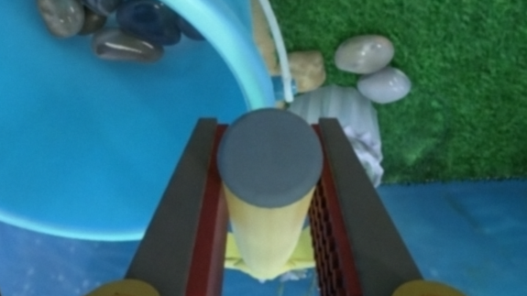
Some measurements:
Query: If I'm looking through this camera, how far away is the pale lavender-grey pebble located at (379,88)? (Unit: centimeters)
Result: About 41.4 cm.
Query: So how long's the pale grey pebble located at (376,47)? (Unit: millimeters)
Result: About 48 mm.
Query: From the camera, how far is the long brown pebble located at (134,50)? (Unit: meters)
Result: About 0.386 m.
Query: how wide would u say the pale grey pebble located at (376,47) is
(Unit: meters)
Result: About 0.032 m.
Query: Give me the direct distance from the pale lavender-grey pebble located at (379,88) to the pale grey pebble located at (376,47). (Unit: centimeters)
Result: About 4.5 cm.
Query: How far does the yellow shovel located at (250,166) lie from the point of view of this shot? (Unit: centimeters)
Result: About 8.7 cm.
